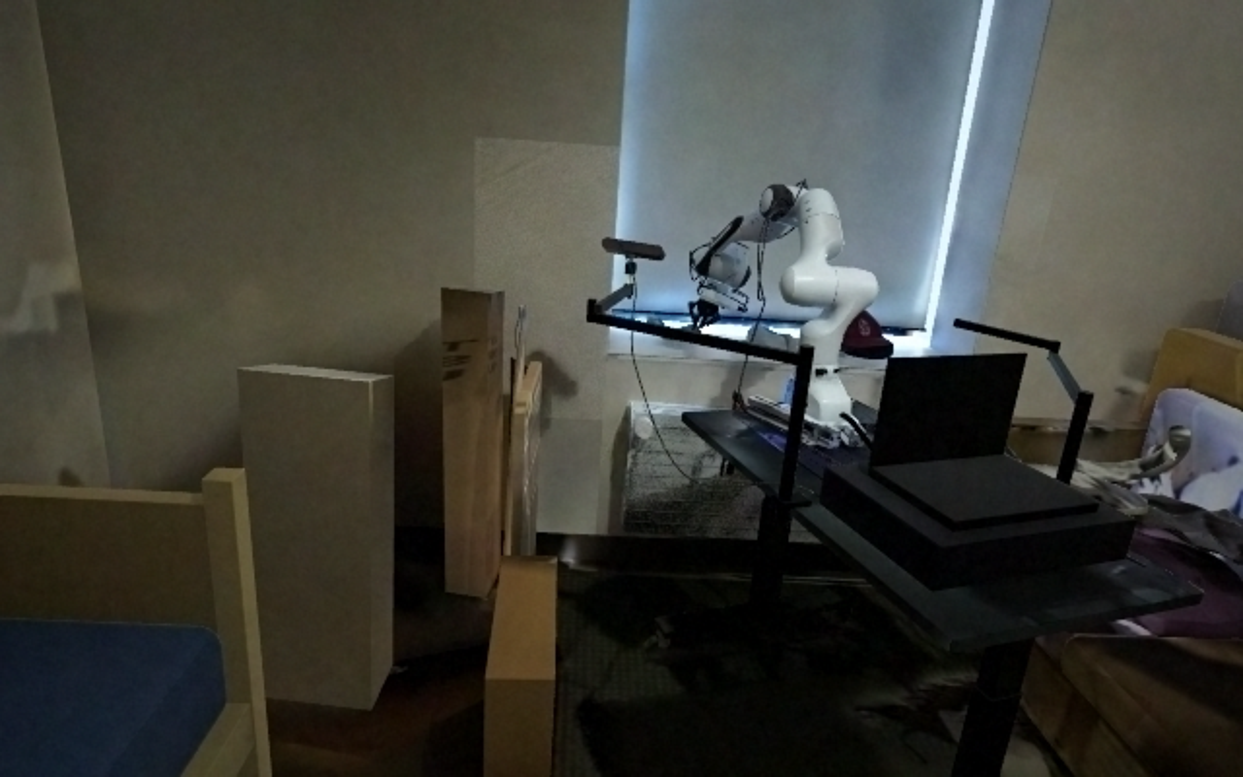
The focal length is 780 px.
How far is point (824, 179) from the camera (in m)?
2.82
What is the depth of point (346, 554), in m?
1.89
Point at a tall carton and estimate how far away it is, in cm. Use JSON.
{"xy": [467, 513], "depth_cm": 246.2}
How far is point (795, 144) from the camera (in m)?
2.78
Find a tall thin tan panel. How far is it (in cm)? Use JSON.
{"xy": [527, 451], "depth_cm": 225.1}
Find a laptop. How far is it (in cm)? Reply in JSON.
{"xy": [962, 418], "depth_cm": 165.8}
